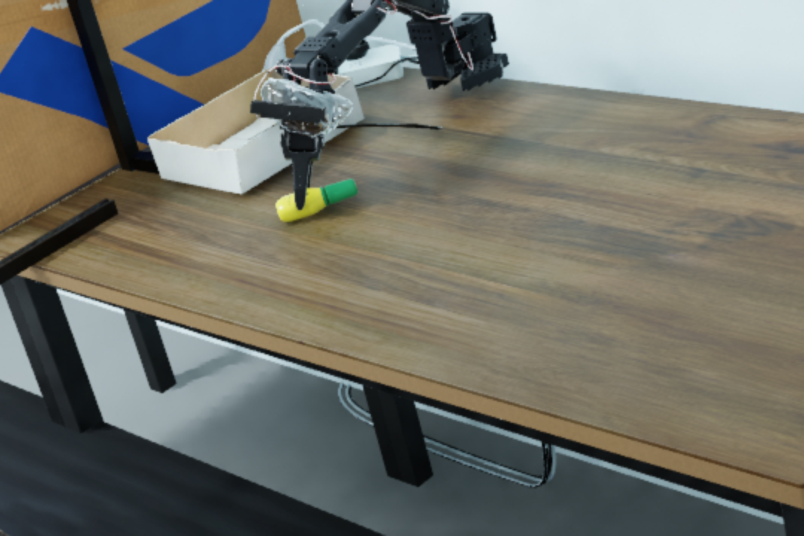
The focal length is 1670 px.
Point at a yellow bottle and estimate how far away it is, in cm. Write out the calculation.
Location: (319, 195)
Edges: (277, 212), (327, 195)
Apparent size = √((327 - 277)² + (212 - 195)²) = 53 px
Actual size ≈ 6.3 cm
Distance = focal length · actual size / apparent size = 1670 · 6.3 / 53 = 198.5 cm
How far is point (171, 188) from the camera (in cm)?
218.2
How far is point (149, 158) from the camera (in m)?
2.24
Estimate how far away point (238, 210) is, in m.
2.06
